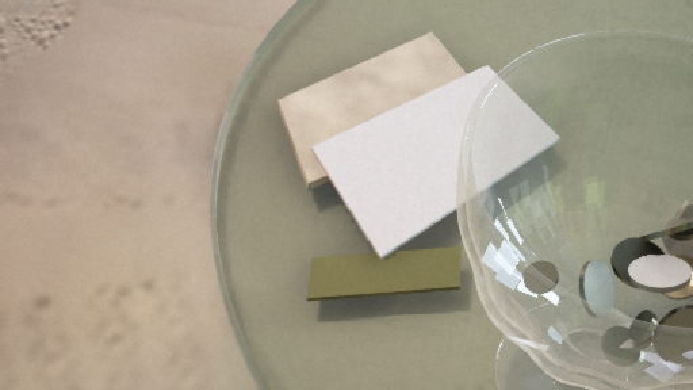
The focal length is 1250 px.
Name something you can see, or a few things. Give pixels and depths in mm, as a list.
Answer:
- beige rectangular slab (412, 61): 459 mm
- thin flat rectangular strip (428, 271): 400 mm

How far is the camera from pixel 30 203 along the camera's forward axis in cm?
42.4

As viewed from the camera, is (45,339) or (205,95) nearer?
(45,339)

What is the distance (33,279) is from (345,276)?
0.101m

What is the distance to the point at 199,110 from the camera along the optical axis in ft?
1.496

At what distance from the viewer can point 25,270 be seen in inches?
15.98

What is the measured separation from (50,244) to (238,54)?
4.29 inches

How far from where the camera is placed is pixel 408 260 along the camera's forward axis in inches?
15.86

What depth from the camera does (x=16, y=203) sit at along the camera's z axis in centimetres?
42.3

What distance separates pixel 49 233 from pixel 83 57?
0.276 ft

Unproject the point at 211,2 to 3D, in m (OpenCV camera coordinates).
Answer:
(-0.053, -0.076, 0.493)

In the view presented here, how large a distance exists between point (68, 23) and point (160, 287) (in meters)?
0.131

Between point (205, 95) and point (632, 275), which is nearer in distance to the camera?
point (632, 275)

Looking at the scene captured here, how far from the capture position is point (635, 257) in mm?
336

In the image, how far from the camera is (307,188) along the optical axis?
0.421 m

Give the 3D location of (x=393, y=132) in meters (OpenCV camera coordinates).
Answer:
(0.016, -0.022, 0.433)

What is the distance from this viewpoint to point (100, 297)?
1.315ft

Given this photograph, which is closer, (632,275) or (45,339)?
(632,275)
